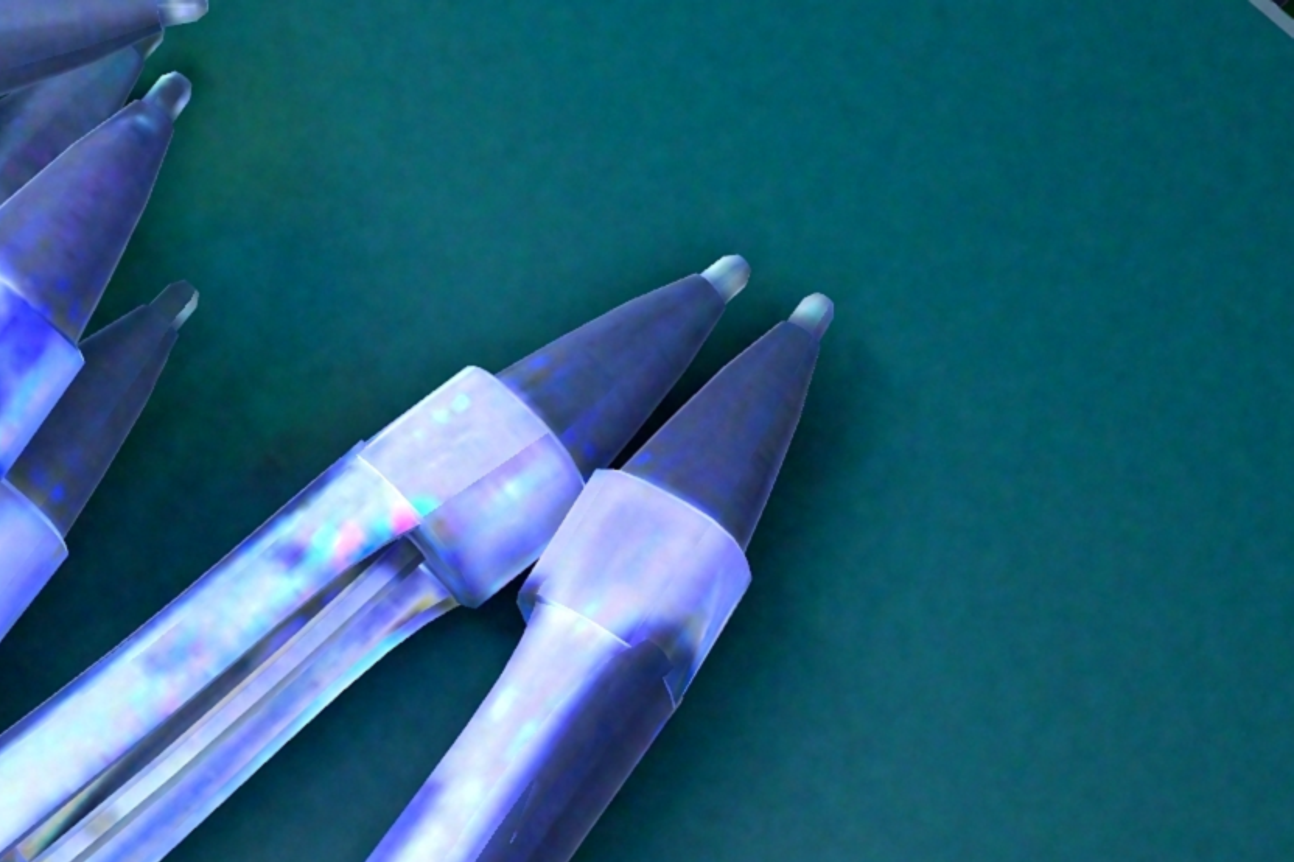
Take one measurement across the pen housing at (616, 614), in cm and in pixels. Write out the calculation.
Real size: about 2.2 cm
Endpoints: (535, 567), (701, 664)
Size in pixels = sqrt((701 - 535)^2 + (664 - 567)^2) = 192 px
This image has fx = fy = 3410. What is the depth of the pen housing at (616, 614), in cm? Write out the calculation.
Depth = focal length * real size / size in pixels = 3410 * 2.2 / 192 = 39.1 cm
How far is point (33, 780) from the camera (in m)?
0.37
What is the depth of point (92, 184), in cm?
38.1
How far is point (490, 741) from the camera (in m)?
0.37
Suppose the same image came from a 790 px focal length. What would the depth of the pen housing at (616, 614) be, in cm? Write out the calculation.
Depth = focal length * real size / size in pixels = 790 * 2.2 / 192 = 9.1 cm
